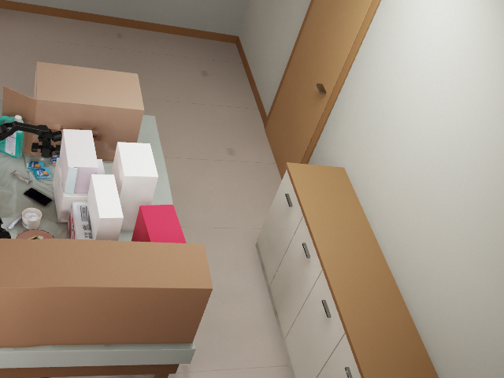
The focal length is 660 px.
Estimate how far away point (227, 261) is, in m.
4.840
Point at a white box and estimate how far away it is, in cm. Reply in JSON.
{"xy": [100, 205], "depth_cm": 360.9}
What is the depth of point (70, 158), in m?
3.768
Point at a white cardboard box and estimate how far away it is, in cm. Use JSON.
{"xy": [78, 157], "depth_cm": 379.6}
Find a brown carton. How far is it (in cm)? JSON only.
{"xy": [129, 294], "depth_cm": 320.1}
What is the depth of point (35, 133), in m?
4.054
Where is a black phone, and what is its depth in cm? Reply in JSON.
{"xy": [40, 197], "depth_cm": 406.6}
